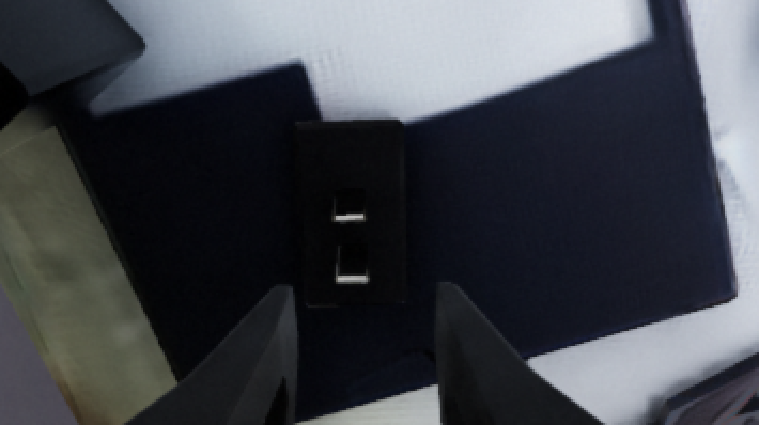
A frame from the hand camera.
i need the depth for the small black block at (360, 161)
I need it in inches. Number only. 5.5
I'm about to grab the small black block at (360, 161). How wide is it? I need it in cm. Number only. 2.3
